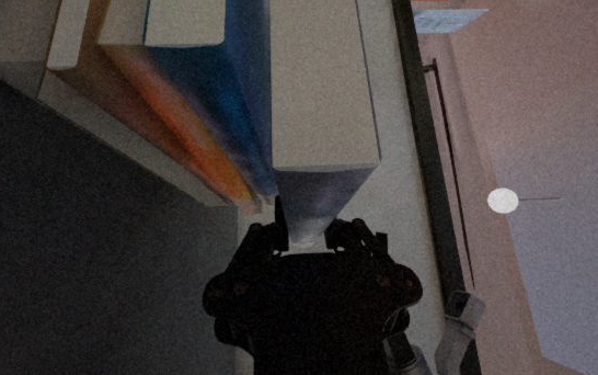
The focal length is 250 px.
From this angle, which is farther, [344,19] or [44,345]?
[44,345]

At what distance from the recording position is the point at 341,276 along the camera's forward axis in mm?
110

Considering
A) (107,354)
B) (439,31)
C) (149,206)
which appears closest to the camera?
(107,354)

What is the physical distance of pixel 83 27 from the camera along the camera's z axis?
2.83 inches

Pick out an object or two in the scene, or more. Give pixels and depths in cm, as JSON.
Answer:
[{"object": "thin rectangular panel", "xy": [448, 20], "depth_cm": 70.9}]

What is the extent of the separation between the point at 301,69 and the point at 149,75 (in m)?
0.061

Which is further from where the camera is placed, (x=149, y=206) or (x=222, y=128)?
(x=149, y=206)

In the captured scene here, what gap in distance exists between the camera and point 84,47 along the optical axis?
0.071 m

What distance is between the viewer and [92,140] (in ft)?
0.490

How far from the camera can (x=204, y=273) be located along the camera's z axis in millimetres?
318

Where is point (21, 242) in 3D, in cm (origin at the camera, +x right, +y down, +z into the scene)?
(-11.7, 2.3, 11.0)

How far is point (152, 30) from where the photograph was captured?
2.51 inches

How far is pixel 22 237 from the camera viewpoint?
110mm

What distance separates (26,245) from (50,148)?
45 millimetres

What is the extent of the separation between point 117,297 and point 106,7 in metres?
0.164

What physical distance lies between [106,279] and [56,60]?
5.34 inches

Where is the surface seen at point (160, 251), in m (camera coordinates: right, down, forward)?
(-0.118, 0.054, 0.219)

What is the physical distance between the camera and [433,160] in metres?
0.531
